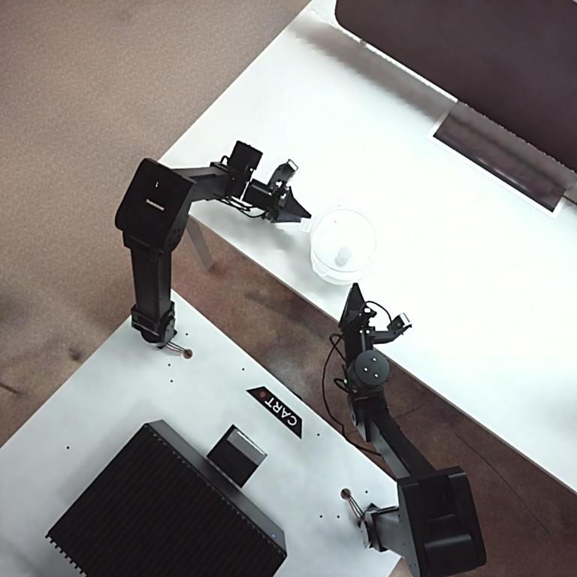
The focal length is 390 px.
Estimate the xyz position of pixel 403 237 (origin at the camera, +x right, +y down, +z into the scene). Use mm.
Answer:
(293, -129, 996)

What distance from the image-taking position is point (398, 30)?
1032 millimetres

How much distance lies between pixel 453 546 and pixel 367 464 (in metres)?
0.394

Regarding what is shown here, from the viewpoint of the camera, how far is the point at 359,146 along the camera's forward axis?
1.057 m

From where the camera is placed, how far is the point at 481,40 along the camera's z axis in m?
0.927

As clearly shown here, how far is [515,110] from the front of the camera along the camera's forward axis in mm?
1012

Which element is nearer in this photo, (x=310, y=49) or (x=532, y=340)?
(x=532, y=340)

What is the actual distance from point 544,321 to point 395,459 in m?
0.638

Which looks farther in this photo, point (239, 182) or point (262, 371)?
point (262, 371)

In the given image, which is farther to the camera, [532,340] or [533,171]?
[533,171]

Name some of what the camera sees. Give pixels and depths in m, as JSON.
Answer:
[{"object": "black computer", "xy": [187, 499], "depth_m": 0.692}]

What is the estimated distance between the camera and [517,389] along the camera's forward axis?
914 millimetres

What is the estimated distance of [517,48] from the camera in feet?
2.929

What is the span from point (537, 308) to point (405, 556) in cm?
72.0

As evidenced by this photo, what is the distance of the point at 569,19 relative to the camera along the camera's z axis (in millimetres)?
791

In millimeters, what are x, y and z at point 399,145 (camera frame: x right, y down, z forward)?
(301, -389, 1065)

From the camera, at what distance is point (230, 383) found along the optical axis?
0.883 metres

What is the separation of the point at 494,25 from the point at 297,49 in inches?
20.11
